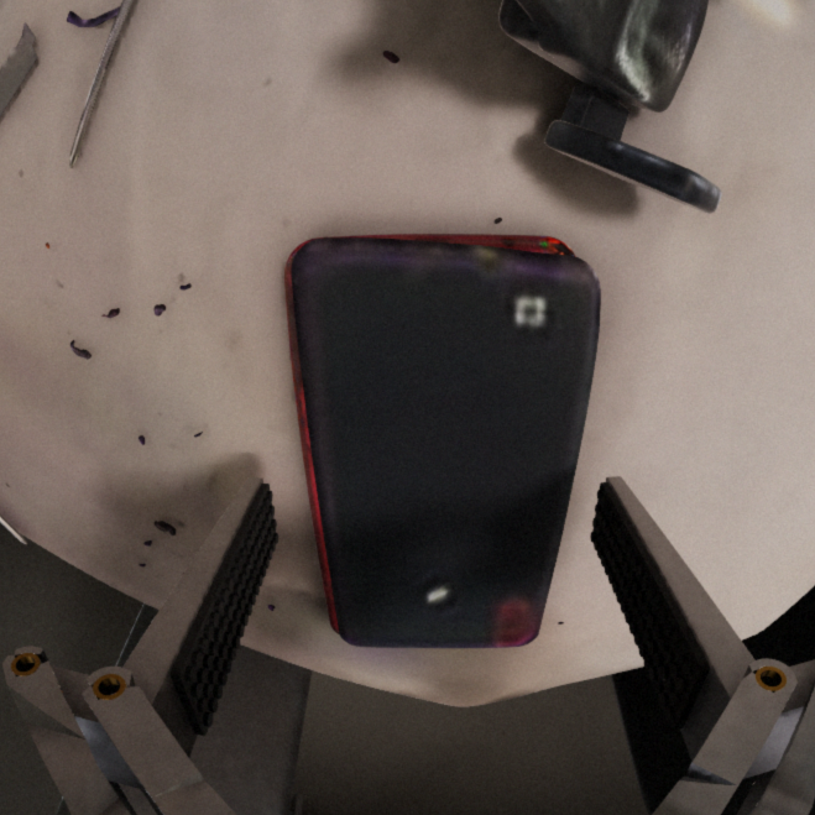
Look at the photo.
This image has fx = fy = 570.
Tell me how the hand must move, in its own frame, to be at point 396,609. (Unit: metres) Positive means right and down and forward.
-0.014, +0.062, +0.012
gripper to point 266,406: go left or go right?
left
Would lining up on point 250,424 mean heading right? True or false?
False.
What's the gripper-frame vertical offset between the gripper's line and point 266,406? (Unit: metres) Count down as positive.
-0.022
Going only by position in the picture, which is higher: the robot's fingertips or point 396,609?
The robot's fingertips.
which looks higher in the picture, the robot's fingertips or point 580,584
The robot's fingertips.
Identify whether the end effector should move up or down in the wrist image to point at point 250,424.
up
